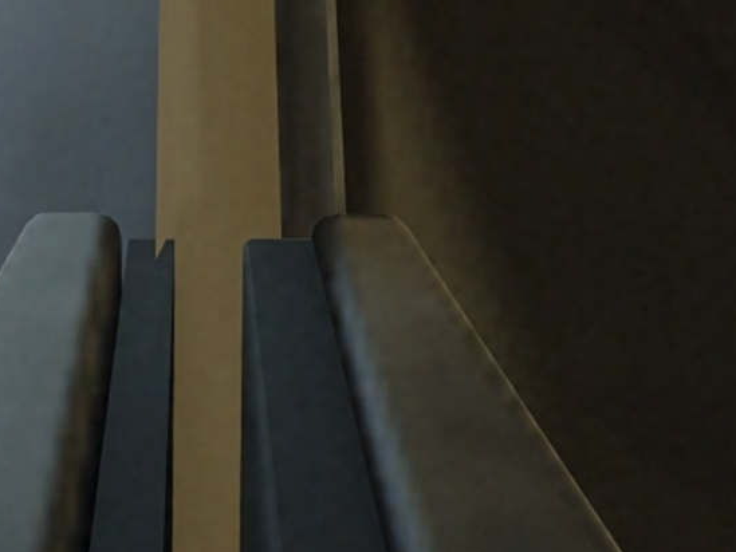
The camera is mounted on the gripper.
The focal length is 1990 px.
<question>Camera distance of the spot at x=132, y=244?
1: 45 mm 2: 86 mm</question>
<answer>2: 86 mm</answer>
<question>Camera distance of the spot at x=158, y=273?
1: 41 mm 2: 81 mm</question>
<answer>2: 81 mm</answer>
<question>Camera distance of the spot at x=417, y=405?
1: 115 mm 2: 63 mm</question>
<answer>2: 63 mm</answer>
<question>Camera distance of the spot at x=228, y=122?
1: 174 mm 2: 262 mm 3: 116 mm 4: 77 mm</question>
<answer>3: 116 mm</answer>
<question>Camera distance of the spot at x=653, y=436?
1: 535 mm 2: 165 mm 3: 297 mm 4: 92 mm</question>
<answer>2: 165 mm</answer>
<question>Camera distance of the spot at x=110, y=109?
1: 188 mm 2: 368 mm</question>
<answer>1: 188 mm</answer>
<question>How far is the spot at x=519, y=347 from where the picture was taken?
1: 262 mm 2: 169 mm</question>
<answer>2: 169 mm</answer>
<question>Tell me the distance between the spot at x=110, y=109 and the spot at x=417, y=405.
1: 31 mm 2: 130 mm 3: 63 mm 4: 15 mm</question>
<answer>2: 130 mm</answer>
